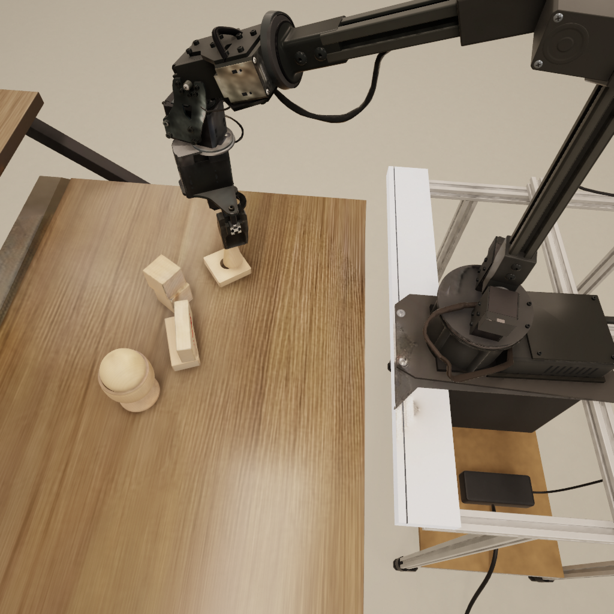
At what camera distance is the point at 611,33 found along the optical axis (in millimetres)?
213

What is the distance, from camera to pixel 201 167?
41.8cm

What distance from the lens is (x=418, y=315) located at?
1.845 ft

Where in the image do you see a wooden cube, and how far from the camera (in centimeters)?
(165, 279), 49.7 centimeters

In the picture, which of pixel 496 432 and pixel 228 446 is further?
pixel 496 432

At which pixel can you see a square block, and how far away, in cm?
(218, 271), 56.5 cm

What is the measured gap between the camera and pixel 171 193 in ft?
2.117

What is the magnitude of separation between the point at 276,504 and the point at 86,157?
50.5 centimetres

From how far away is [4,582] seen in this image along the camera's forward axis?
39.6cm

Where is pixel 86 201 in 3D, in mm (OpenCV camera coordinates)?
(-300, -144, 632)

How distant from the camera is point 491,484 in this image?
37.30 inches

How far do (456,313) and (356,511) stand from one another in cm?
21.6

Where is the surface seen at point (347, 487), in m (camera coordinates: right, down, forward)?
(0.039, 0.174, 0.448)

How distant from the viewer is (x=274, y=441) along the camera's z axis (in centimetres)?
46.8

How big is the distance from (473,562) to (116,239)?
87.2 centimetres

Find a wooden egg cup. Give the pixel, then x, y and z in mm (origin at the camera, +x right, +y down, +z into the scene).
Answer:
(147, 396), at (-164, 92, 478)

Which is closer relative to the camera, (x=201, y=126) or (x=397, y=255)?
(x=201, y=126)

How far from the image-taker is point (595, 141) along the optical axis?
30.3 cm

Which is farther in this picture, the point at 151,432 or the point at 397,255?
the point at 397,255

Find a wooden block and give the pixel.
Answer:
(182, 306)

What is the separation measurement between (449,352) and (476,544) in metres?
0.267
